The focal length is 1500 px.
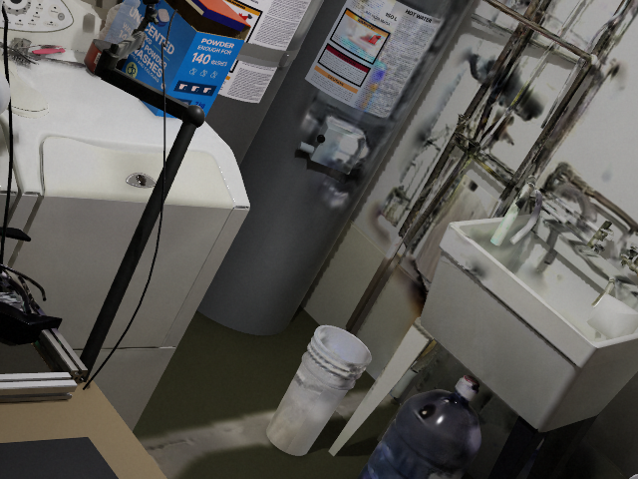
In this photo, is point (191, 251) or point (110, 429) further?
point (191, 251)

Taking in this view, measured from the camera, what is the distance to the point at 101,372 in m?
3.793

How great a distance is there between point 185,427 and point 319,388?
0.402 meters

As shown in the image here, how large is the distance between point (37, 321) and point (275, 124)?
1.986m

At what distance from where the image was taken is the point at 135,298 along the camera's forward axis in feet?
12.111

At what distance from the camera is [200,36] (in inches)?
143.73

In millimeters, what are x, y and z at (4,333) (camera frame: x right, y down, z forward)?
(-589, 176, 2814)

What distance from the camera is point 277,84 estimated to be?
4.310 m

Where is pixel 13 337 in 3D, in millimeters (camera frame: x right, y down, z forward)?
(-573, 184, 2818)

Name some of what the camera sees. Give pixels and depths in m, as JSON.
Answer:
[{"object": "water jug", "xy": [407, 419], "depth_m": 4.321}, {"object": "white bucket", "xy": [330, 358], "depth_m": 4.326}]

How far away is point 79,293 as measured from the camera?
11.663 feet

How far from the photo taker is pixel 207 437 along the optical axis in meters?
4.341

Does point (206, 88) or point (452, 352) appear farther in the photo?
point (452, 352)

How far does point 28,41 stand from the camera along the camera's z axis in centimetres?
372.3

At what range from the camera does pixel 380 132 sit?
4.713 meters

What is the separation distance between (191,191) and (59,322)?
809 mm

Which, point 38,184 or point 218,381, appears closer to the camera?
point 38,184

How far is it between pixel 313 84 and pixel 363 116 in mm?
184
